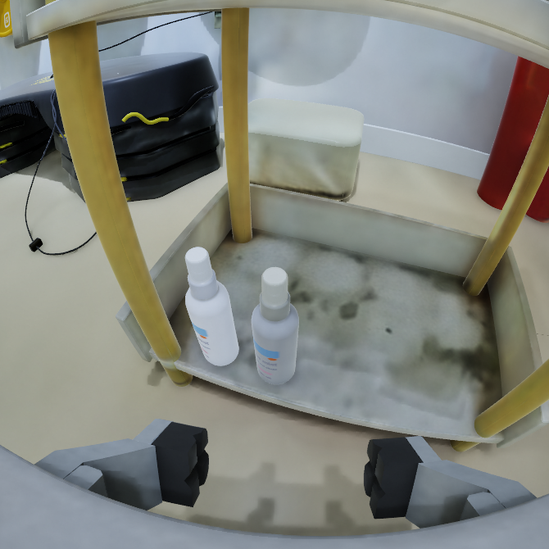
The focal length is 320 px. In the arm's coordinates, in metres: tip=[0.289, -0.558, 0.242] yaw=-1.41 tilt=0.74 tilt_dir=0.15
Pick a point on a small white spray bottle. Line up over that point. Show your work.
Small white spray bottle: pixel (212, 311)
Where the gripper would land: (284, 499)
Offset right in the picture: about -0.064 m
Offset up in the picture: about 0.123 m
Picture right, in the arm's axes = (cos(yaw), sin(yaw)) = (cos(-1.41), sin(-1.41)) = (0.160, -0.987)
Picture up, in the arm's axes = (-sin(yaw), cos(yaw)) = (0.987, 0.160)
Move = offset right * picture right + offset up * picture up = -0.064 * (0.160, -0.987) + 0.123 * (0.987, 0.160) = (0.111, 0.083) m
New position = tip + move = (0.289, -0.558) + (0.111, 0.083) = (0.400, -0.475) m
Distance to move = sqrt(0.111^2 + 0.083^2) = 0.139 m
Lined up before the move (within 0.02 m)? 0.139 >= 0.02, so no
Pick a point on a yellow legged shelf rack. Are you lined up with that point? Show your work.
Yellow legged shelf rack: pixel (424, 342)
Where the gripper would land: (284, 499)
Offset right in the picture: about 0.146 m
Offset up in the picture: about 0.162 m
Picture right, in the arm's axes = (cos(yaw), sin(yaw)) = (cos(-1.41), sin(-1.41)) = (0.160, -0.987)
Picture up, in the arm's axes = (-sin(yaw), cos(yaw)) = (0.987, 0.160)
Move = offset right * picture right + offset up * picture up = 0.146 * (0.160, -0.987) + 0.162 * (0.987, 0.160) = (0.183, -0.118) m
New position = tip + move = (0.289, -0.558) + (0.183, -0.118) = (0.472, -0.676) m
Distance to move = sqrt(0.183^2 + (-0.118)^2) = 0.218 m
Lined up (within 0.02 m)? 0.218 >= 0.02, so no
